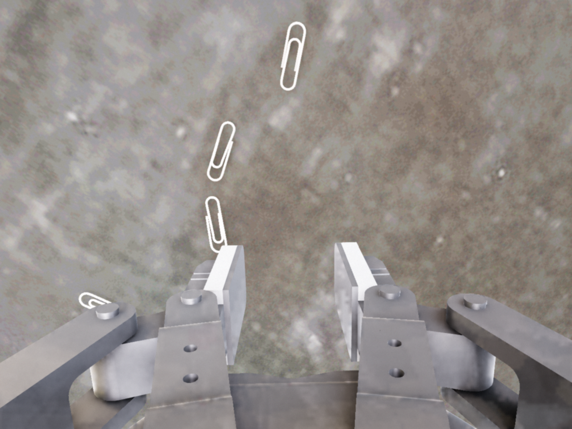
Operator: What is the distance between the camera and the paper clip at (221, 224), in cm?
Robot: Roughly 23.3 centimetres.
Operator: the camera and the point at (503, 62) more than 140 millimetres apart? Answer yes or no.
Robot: Yes.
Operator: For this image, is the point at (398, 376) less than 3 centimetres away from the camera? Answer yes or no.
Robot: No.
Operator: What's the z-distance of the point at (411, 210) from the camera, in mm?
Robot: Roughly 233 millimetres.
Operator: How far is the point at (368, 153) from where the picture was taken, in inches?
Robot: Roughly 8.9 inches.
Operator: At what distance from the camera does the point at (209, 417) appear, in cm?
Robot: Roughly 6.4 centimetres.
